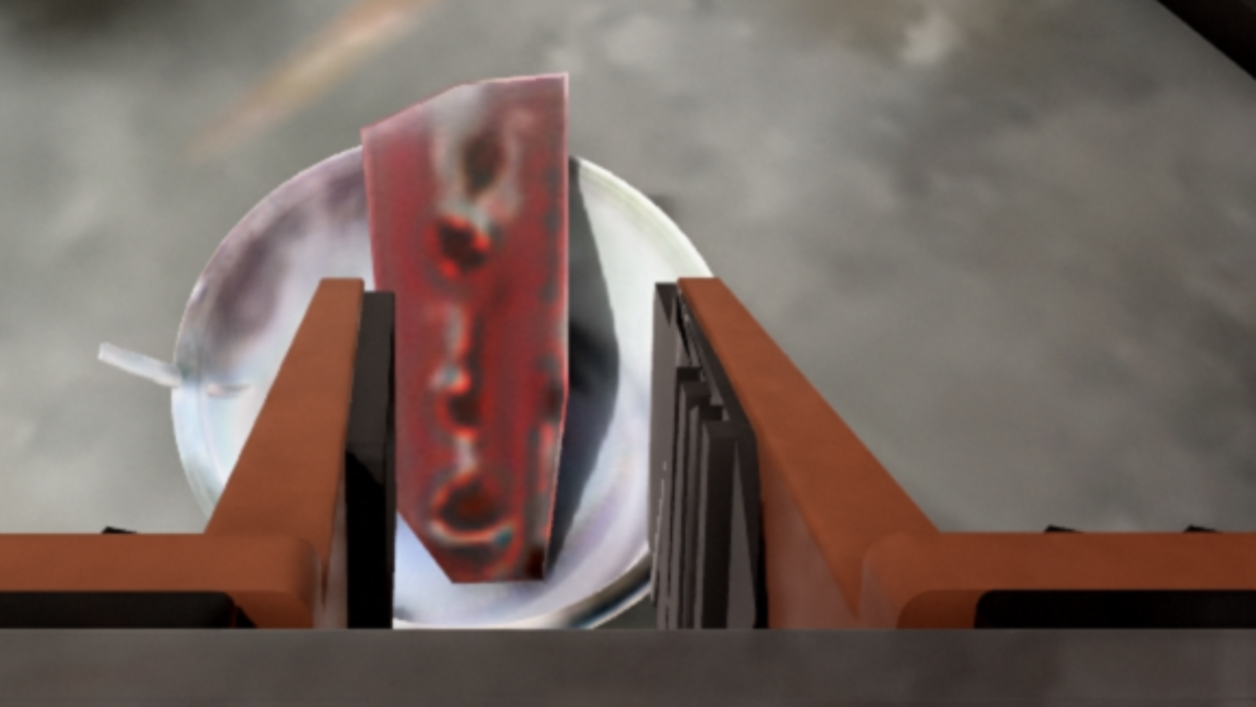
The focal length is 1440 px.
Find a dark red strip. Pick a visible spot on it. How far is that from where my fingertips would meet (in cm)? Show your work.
Where the fingertips would meet: pixel (518, 408), depth ≈ 14.3 cm
Dark red strip: pixel (454, 235), depth ≈ 23.5 cm
Forward = object depth - fingertip depth = 23.5 - 14.3 = 9.2 cm
Right of the fingertips ≈ -0.4 cm
Down from the fingertips ≈ -1.4 cm
Straight-line distance = √(forward² + right² + down²) = √(9.2² + (-0.4)² + (-1.4)²) = 9.3 cm
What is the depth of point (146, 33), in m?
0.307
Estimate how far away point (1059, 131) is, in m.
0.292
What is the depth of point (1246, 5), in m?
0.291
